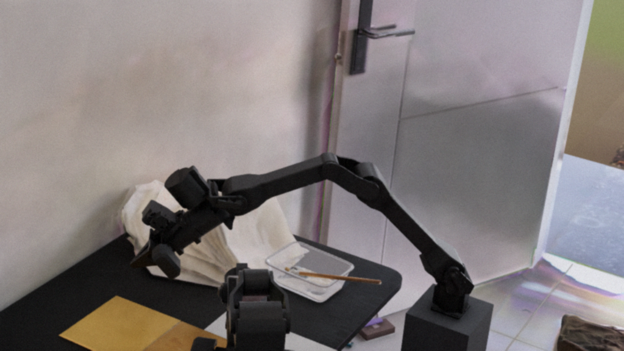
In camera coordinates, the spot at pixel (263,331) has a depth of 4.9 feet.
For the brush near (301,273) versus the spot at pixel (489,219), closer to the camera is the brush near (301,273).
The camera's distance to the spot at pixel (165,55) comes out to 7.8 feet.
